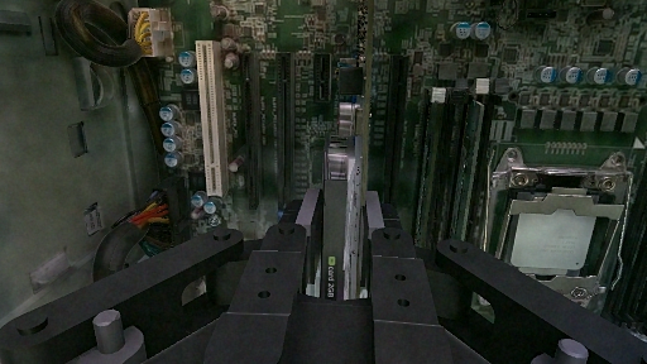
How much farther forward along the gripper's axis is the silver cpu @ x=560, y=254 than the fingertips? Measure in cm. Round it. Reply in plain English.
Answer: The silver cpu @ x=560, y=254: 7 centimetres.
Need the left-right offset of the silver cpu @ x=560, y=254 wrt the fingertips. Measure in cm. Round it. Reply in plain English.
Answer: Something like 13 centimetres right.
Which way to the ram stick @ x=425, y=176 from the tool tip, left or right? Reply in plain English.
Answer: Right, judging by the image.
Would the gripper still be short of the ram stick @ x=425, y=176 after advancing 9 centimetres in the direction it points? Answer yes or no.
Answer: no
